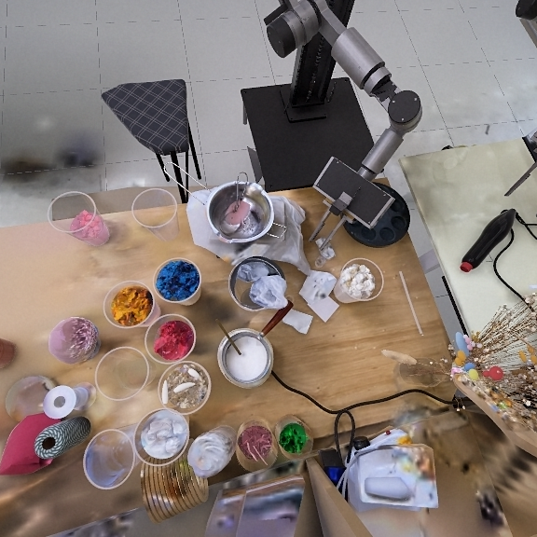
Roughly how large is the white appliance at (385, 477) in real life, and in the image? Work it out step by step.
True span ≈ 14.5 cm
Edges: (355, 479), (435, 476)
Span in pixels = √((435 − 355)² + (479 − 476)²) = 80 px
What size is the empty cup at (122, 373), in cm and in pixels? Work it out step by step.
True span ≈ 9.5 cm
Edges: (104, 355), (140, 391)
Span in pixels = √((140 − 104)² + (391 − 355)²) = 51 px
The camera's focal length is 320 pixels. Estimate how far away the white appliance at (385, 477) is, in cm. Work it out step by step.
Depth = focal length × true span ÷ span in pixels = 320 × 14.5 ÷ 80 = 58.0 cm
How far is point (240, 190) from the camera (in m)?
0.666
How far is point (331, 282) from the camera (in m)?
0.786
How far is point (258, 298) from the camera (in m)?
0.558
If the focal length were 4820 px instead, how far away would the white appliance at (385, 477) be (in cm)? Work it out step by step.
Depth = focal length × true span ÷ span in pixels = 4820 × 14.5 ÷ 80 = 873.6 cm
